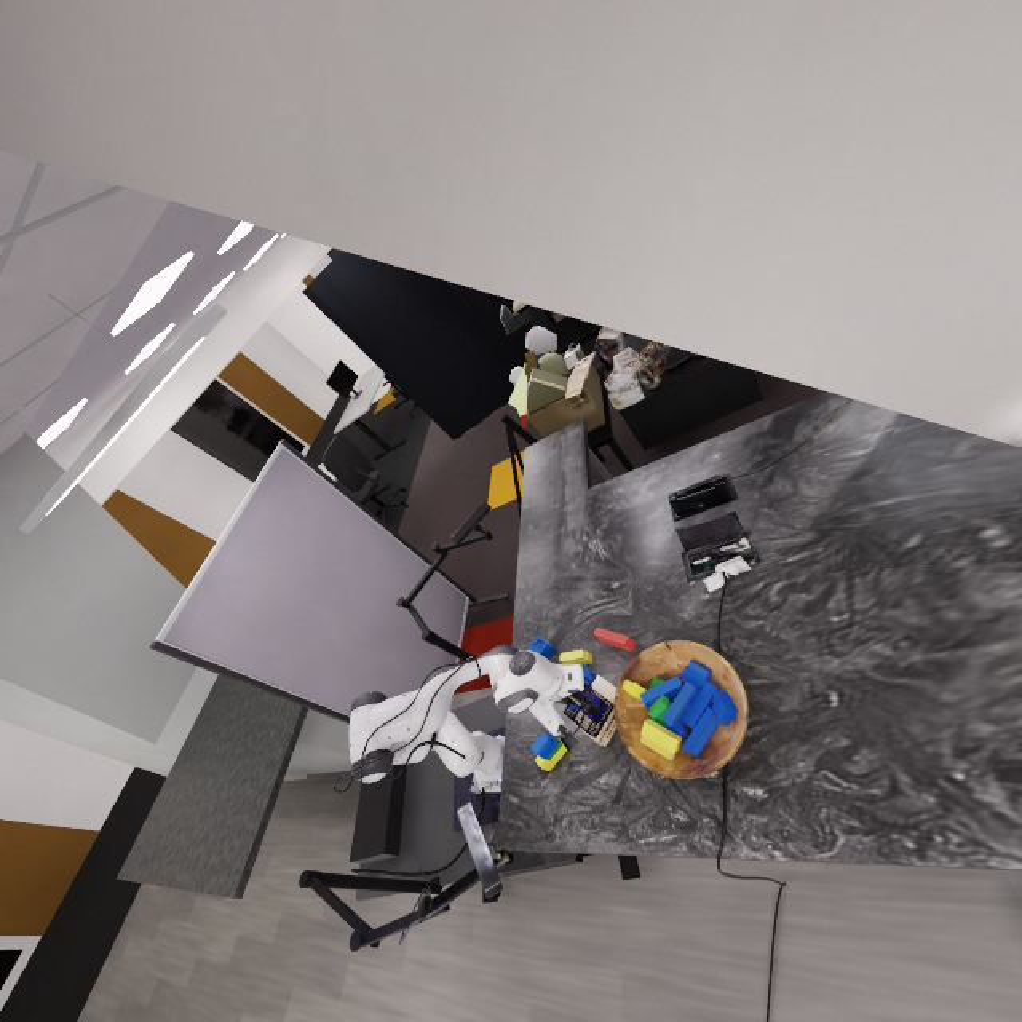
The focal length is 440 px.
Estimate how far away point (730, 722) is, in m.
1.14
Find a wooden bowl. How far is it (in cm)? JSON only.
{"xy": [647, 668], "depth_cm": 132.3}
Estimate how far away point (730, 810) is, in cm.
106.0
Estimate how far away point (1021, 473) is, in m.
1.09
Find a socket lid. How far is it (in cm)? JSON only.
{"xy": [705, 530], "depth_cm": 147.5}
